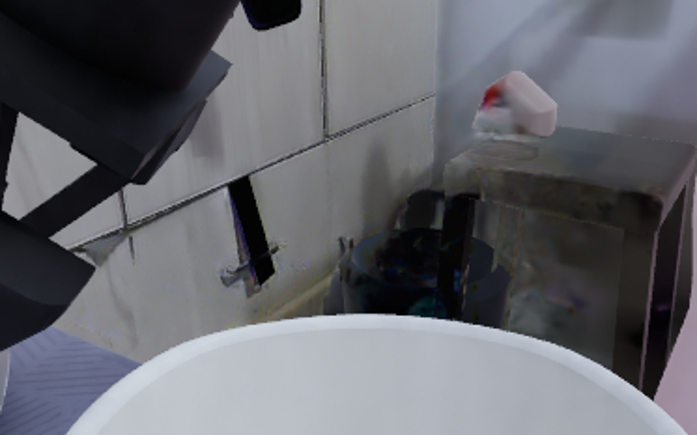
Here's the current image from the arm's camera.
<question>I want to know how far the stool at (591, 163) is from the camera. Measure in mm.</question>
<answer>787 mm</answer>
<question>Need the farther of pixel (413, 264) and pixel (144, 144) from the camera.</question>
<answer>Pixel (413, 264)</answer>
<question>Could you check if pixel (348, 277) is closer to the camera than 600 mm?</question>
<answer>No</answer>
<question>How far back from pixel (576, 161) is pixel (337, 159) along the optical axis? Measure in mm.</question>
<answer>247 mm</answer>
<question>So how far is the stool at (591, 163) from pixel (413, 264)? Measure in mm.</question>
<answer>431 mm</answer>
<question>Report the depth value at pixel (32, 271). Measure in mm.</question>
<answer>133 mm</answer>
